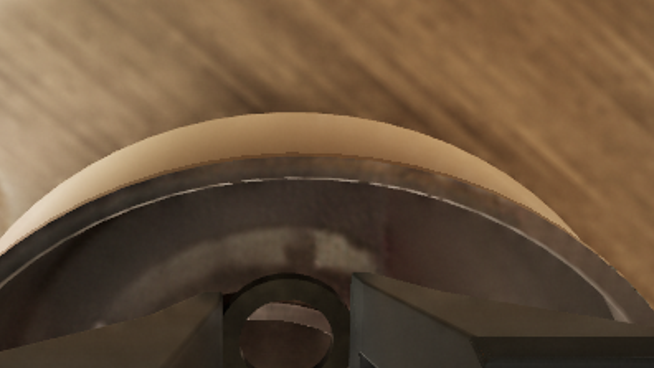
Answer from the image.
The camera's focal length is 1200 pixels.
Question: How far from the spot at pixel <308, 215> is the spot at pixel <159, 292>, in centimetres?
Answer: 2.9

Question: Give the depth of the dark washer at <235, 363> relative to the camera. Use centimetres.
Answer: 17.1

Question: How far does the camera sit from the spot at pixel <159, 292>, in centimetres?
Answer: 20.5

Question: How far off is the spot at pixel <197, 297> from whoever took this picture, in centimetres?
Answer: 15.7

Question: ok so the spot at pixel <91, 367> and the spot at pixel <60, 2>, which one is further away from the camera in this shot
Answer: spot at pixel <60, 2>

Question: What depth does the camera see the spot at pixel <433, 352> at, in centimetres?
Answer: 11.0

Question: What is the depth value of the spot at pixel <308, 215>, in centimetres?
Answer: 20.3

